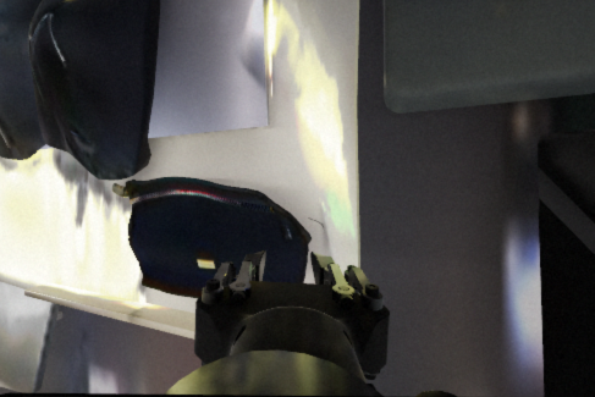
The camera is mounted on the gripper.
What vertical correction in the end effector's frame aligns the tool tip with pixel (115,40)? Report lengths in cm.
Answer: It's 25.2 cm up.
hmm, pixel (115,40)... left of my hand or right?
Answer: Going by the photo, left.
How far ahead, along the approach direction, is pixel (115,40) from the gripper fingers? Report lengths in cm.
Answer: Pixel (115,40) is 9.2 cm ahead.
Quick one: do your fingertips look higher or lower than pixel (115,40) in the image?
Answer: The fingertips are lower in the image.
